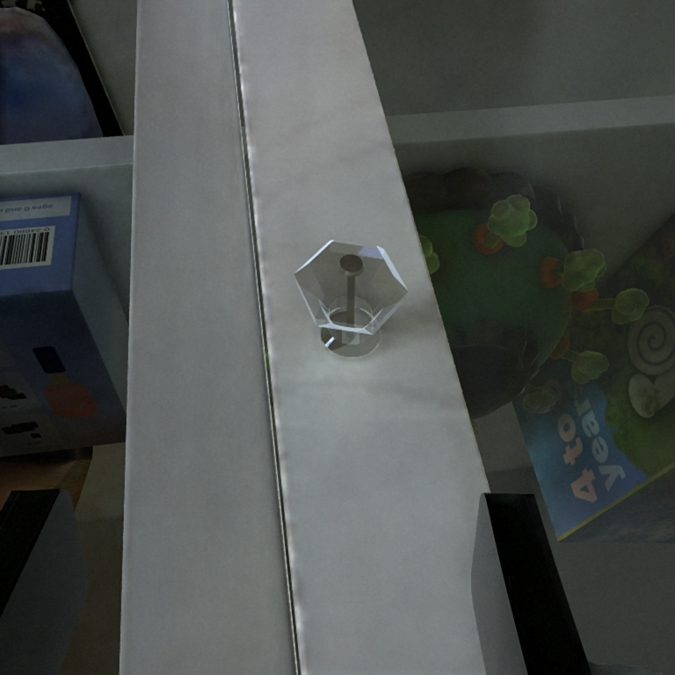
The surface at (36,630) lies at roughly 3.8 inches from the camera.
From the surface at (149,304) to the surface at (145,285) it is 0.4 inches.
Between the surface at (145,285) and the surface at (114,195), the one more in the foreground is the surface at (145,285).
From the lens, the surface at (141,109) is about 12.6 inches away.
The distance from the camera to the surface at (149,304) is 10.1 inches.
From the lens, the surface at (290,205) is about 10.8 inches away.
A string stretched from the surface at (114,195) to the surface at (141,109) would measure 2.1 inches.
